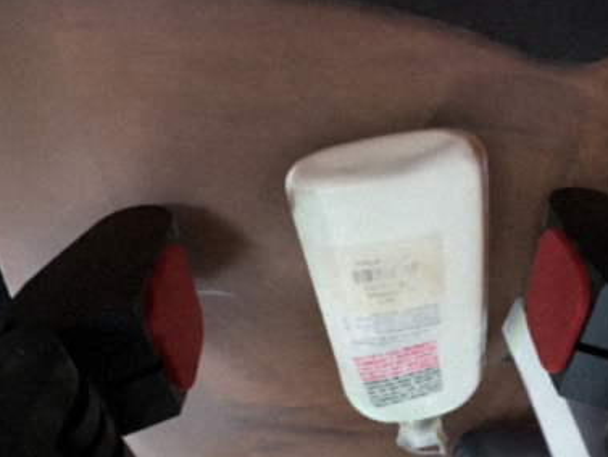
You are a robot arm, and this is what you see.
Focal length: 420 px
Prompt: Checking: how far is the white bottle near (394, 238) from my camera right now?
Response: 10 centimetres.

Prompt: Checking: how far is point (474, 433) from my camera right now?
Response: 18 centimetres.

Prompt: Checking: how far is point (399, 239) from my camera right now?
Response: 10 centimetres.

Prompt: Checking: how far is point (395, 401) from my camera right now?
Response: 13 centimetres.

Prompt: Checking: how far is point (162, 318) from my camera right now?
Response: 9 centimetres.

